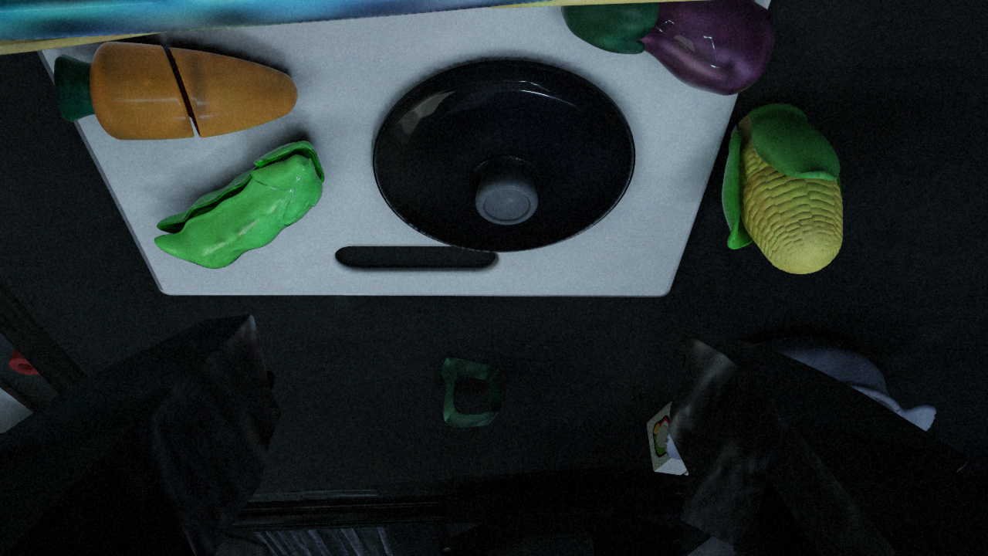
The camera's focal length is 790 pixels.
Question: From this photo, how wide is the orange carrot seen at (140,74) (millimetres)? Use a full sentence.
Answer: A grasp on the orange carrot seen at (140,74) requires a jaw opening of about 43 millimetres.

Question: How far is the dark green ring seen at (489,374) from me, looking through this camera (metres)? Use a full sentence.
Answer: The estimated depth of the dark green ring seen at (489,374) from the camera is 0.516 metres.

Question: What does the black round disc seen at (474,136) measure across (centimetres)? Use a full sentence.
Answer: The true width of the black round disc seen at (474,136) is 11.4 centimetres.

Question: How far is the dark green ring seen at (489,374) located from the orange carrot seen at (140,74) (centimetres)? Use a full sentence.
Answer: The straight-line distance between the dark green ring seen at (489,374) and the orange carrot seen at (140,74) is 29.8 centimetres.

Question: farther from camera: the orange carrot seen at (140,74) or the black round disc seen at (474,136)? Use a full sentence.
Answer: Between the orange carrot seen at (140,74) and the black round disc seen at (474,136), the greater distance from the camera belongs to the black round disc.

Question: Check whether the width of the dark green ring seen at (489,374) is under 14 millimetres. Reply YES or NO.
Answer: NO

